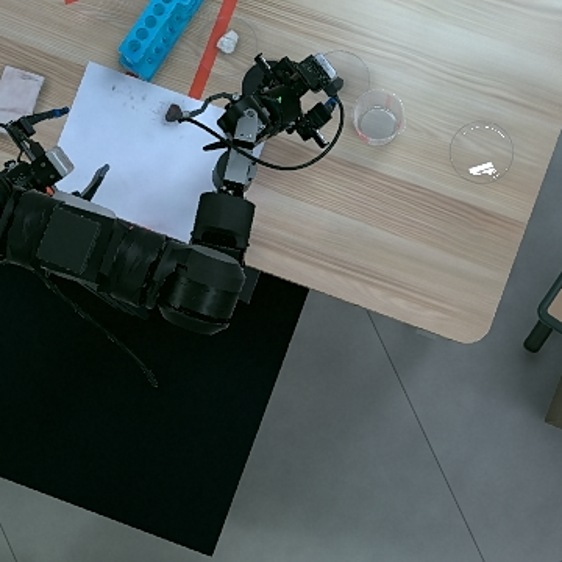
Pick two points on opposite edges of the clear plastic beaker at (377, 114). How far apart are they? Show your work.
True size: about 8.0 cm
Edges: (366, 92), (390, 140)
Size in the image = sqrt((390 - 366)^2 + (140 - 92)^2) = 54 px
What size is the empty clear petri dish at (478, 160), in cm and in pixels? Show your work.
True size: about 9.4 cm
Edges: (449, 152), (513, 152)
Size in the image = 513 - 449 = 64 px
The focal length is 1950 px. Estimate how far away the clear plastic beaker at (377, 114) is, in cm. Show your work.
Depth = focal length * true size / size in the image = 1950 * 8.0 / 54 = 288.9 cm
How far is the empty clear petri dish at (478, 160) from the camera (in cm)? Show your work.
Depth = focal length * true size / size in the image = 1950 * 9.4 / 64 = 286.4 cm
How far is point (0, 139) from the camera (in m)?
2.995
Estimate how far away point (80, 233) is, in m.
2.421
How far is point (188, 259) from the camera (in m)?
2.441
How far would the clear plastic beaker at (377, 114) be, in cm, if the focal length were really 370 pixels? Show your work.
Depth = focal length * true size / size in the image = 370 * 8.0 / 54 = 54.8 cm
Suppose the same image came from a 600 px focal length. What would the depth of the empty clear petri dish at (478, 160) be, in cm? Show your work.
Depth = focal length * true size / size in the image = 600 * 9.4 / 64 = 88.1 cm
